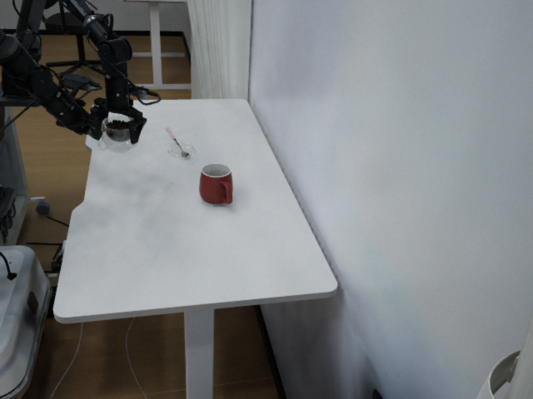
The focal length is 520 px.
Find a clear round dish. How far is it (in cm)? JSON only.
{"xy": [178, 154], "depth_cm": 162.3}
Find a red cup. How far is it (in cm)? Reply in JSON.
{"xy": [221, 189], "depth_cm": 138.2}
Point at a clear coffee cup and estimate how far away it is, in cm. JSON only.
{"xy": [124, 145], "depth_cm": 135.8}
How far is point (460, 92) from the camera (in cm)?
68.7
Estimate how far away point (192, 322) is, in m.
1.241
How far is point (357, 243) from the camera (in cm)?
107.2
